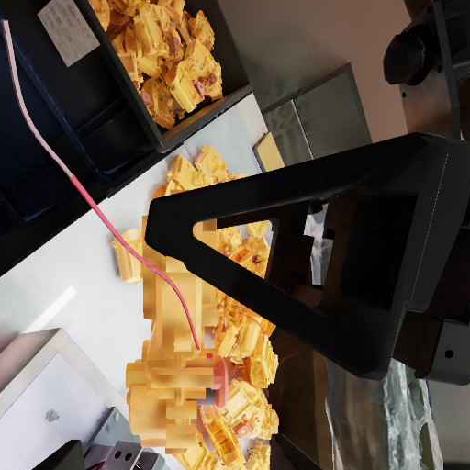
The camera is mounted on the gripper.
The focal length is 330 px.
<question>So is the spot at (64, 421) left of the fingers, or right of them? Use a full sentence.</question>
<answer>With the gripper as reference, the spot at (64, 421) sits to the left.</answer>
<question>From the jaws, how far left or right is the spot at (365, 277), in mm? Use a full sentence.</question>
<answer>In the left-right direction, the spot at (365, 277) is displaced from the claw by 54 mm to the right.</answer>
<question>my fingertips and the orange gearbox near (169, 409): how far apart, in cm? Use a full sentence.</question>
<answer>From the end effector fingertips to the orange gearbox near (169, 409) it is 1.5 cm.</answer>
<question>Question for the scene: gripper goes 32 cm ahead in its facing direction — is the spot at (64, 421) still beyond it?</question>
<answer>No.</answer>
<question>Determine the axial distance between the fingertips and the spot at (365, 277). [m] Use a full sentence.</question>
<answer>The fingertips would draw level with the spot at (365, 277) after a forward move of 0.012 m.</answer>
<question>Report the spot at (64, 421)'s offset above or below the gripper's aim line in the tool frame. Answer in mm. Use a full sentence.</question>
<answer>The TCP, moving up or down in the end effector's frame to center on the spot at (64, 421), needs to go 108 mm down.</answer>
